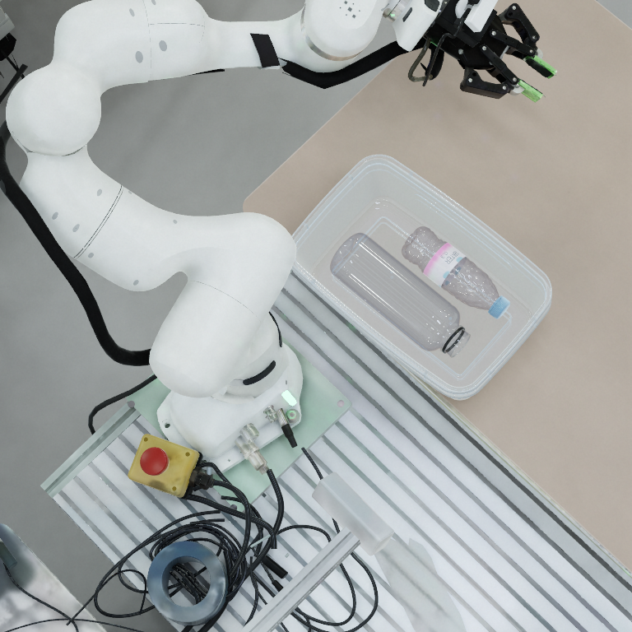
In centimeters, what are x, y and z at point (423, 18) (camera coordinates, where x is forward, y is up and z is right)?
(212.8, 37.8, 13.7)

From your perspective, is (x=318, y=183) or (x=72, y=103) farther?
(x=318, y=183)

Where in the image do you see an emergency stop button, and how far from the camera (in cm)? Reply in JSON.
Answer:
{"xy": [173, 472], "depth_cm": 239.4}

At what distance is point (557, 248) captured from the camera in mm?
2376

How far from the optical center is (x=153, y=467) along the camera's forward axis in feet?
7.76

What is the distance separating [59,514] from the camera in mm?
3210

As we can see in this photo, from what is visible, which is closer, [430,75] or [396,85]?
[430,75]

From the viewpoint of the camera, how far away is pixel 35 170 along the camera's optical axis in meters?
2.05

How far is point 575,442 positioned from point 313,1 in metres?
0.69

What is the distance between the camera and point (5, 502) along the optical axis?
3.23 metres

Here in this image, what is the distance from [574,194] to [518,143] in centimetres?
11.3

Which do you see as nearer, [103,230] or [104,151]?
[103,230]

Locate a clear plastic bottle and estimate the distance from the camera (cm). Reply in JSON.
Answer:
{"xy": [359, 260], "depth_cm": 229.3}

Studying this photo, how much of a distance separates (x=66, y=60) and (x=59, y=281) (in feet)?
4.47

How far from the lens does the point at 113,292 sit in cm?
334.7

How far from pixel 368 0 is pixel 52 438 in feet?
4.66

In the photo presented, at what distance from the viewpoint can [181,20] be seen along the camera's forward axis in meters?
2.08

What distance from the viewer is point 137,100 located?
3479 millimetres

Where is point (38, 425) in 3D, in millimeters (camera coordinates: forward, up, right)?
(3272, -213, -543)
